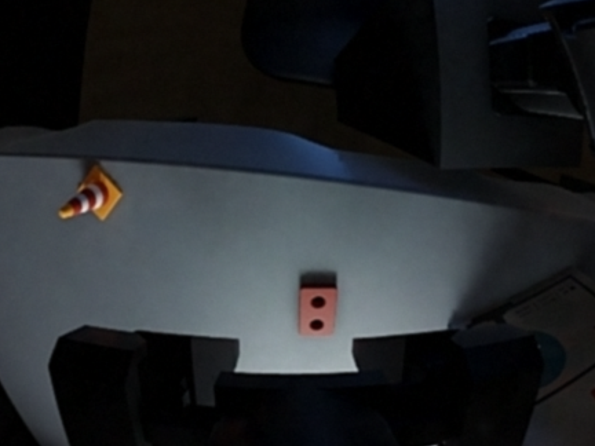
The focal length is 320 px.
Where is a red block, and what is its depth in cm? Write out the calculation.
Position in the image: (310, 309)
Opposite edges: (298, 309), (336, 309)
Span in pixels = 336 − 298 = 38 px
Actual span ≈ 2.6 cm
Depth = focal length × actual span ÷ span in pixels = 320 × 2.6 ÷ 38 = 21.9 cm
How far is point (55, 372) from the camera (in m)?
0.08
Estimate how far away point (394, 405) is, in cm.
9.3
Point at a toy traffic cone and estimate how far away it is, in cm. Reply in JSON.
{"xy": [103, 200], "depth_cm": 18.7}
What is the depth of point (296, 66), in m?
0.63
